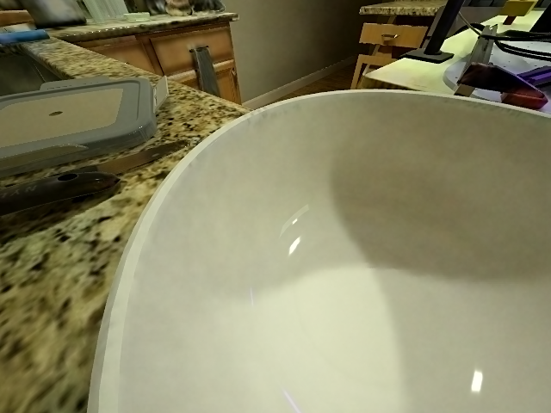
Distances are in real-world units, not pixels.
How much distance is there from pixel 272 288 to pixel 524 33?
73.5cm

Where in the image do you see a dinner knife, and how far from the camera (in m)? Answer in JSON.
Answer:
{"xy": [141, 159], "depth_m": 0.140}

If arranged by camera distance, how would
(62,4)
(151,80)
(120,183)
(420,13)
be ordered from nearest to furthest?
(120,183)
(151,80)
(62,4)
(420,13)

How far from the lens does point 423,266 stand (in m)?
0.076

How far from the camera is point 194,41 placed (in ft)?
3.299

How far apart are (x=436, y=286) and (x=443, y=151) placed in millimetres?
51

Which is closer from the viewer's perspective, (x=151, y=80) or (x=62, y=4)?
(x=151, y=80)

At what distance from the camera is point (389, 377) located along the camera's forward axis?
0.182ft

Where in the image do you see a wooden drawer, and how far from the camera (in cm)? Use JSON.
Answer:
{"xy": [173, 49], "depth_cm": 95.5}

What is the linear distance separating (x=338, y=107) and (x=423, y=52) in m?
0.604

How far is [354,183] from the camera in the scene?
0.288 ft

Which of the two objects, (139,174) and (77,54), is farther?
(77,54)

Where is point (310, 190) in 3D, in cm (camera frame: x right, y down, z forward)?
(1.6, -0.7, 8.7)

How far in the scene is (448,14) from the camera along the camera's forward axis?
1.248 ft

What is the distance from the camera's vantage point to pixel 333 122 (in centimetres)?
6.9

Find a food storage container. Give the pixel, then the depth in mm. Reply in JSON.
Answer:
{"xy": [106, 129], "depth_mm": 159}

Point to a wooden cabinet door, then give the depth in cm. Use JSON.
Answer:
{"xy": [219, 65], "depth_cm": 116.5}

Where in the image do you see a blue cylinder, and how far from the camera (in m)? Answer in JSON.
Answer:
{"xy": [3, 37], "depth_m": 0.516}

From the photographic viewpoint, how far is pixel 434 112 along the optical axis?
0.206ft

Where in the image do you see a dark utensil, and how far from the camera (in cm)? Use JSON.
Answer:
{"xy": [43, 193], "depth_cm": 10.0}

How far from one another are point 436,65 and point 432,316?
56.4 cm

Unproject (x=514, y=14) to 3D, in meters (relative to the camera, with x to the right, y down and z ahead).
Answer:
(0.787, -0.634, 0.610)

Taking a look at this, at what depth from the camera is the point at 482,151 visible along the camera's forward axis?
6.1cm
